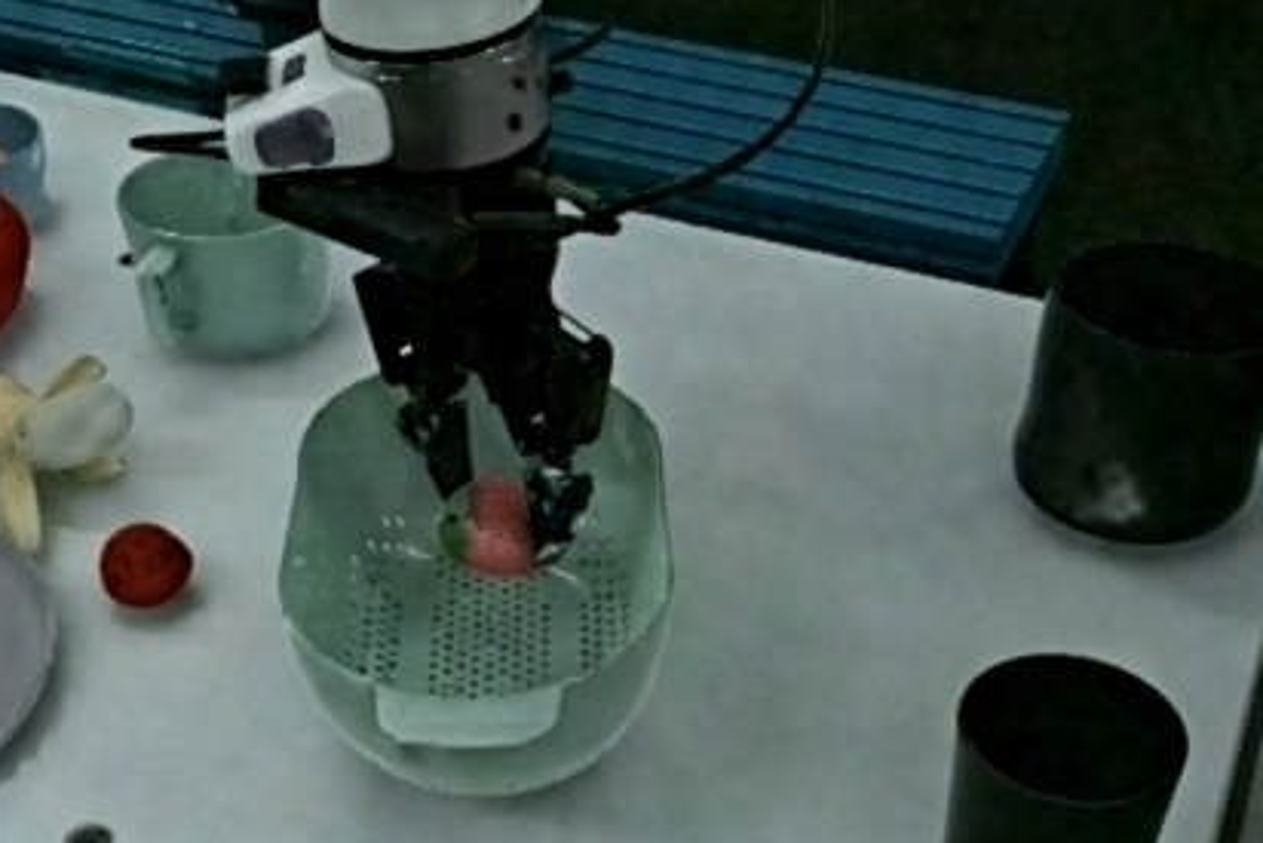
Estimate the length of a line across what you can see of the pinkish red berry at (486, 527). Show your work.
True span ~ 5.0 cm
Edges: (469, 483), (506, 579)
Span in pixels = sqrt((506 - 469)**2 + (579 - 483)**2) = 103 px
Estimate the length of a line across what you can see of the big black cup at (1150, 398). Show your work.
True span ~ 17.0 cm
Edges: (1115, 542), (1189, 245)
Span in pixels = sqrt((1189 - 1115)**2 + (542 - 245)**2) = 306 px
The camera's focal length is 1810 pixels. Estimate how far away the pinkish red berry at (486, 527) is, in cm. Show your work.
Depth = focal length * true span / span in pixels = 1810 * 5.0 / 103 = 87.9 cm
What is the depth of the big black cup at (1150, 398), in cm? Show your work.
Depth = focal length * true span / span in pixels = 1810 * 17.0 / 306 = 100.6 cm
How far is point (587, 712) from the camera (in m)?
0.76
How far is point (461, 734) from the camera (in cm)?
71.6
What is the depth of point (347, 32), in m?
0.69
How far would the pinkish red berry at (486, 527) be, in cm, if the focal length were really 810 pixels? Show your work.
Depth = focal length * true span / span in pixels = 810 * 5.0 / 103 = 39.3 cm
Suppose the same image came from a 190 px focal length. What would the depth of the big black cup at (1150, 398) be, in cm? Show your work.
Depth = focal length * true span / span in pixels = 190 * 17.0 / 306 = 10.6 cm
